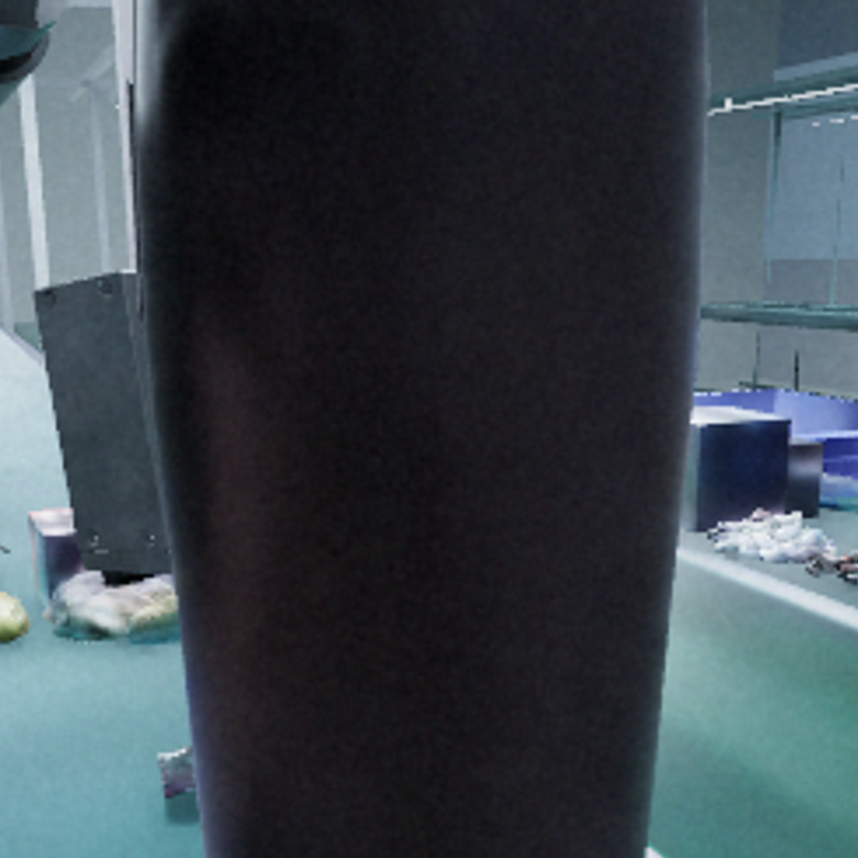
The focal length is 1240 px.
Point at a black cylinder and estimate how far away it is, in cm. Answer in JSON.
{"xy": [499, 12], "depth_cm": 7.3}
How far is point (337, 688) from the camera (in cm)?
8.6
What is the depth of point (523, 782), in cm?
8.9
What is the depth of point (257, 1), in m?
0.074
